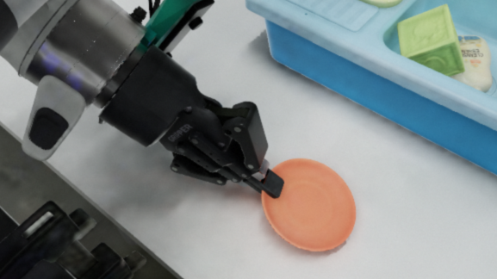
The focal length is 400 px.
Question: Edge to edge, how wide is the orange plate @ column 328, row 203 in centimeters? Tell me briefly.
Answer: 7.8 cm wide.

